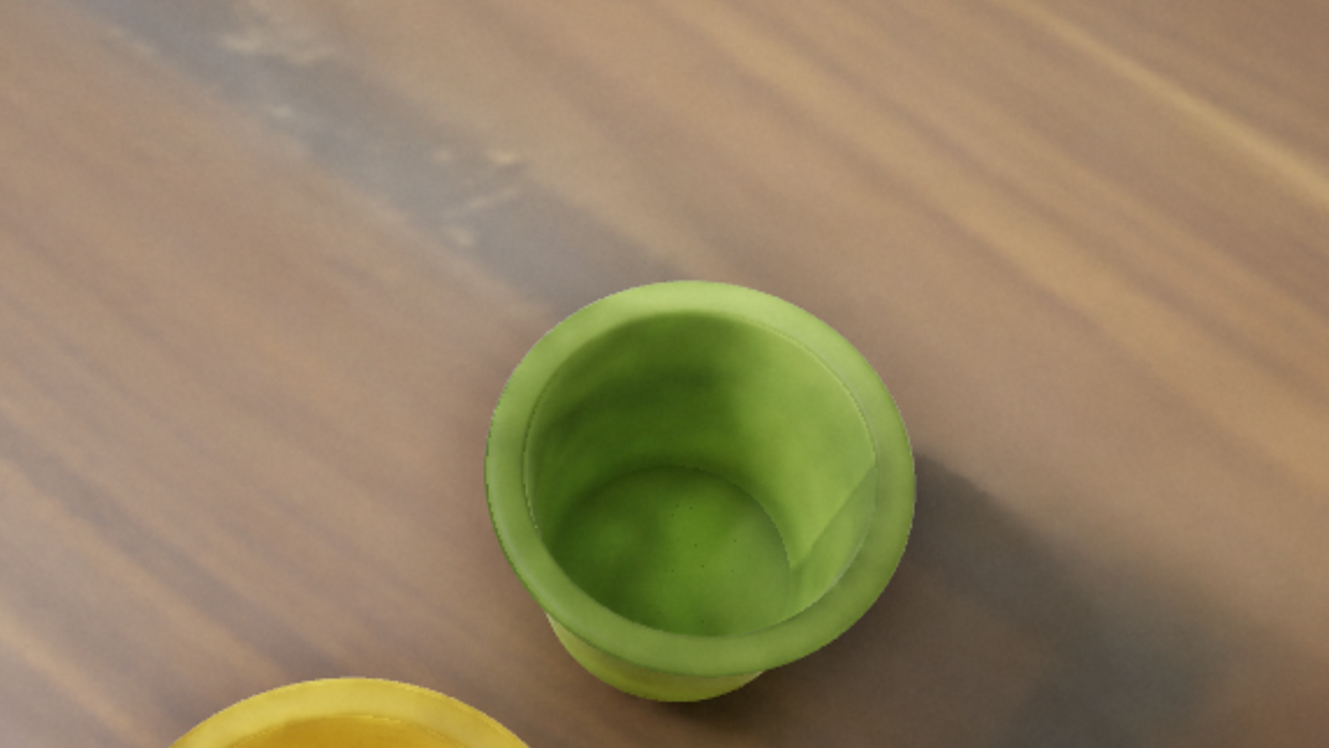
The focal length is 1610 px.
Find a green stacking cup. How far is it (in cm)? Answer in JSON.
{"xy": [714, 473], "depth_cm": 22.7}
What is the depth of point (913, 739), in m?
0.216
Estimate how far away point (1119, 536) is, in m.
0.228
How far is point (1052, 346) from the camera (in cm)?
23.8
